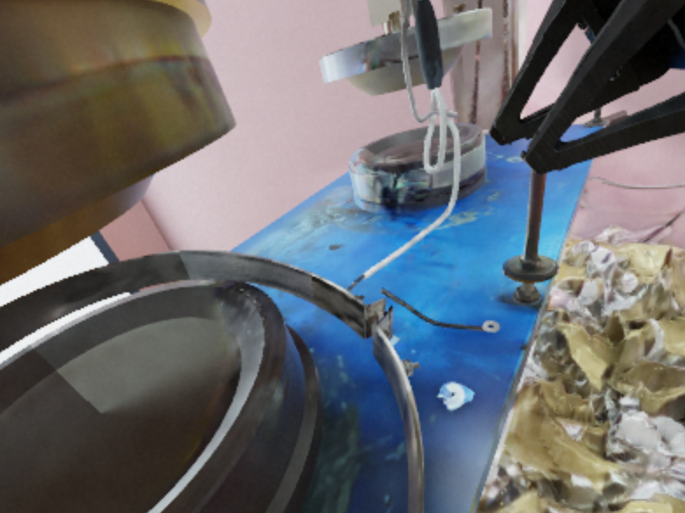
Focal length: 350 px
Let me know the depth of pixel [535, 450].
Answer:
611 mm
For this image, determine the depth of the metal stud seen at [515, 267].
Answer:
272 mm
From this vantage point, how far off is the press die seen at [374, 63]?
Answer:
403 mm
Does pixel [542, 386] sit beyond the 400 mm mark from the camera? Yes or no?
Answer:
Yes
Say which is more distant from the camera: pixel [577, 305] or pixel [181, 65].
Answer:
Pixel [577, 305]
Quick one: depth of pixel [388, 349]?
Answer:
203 mm
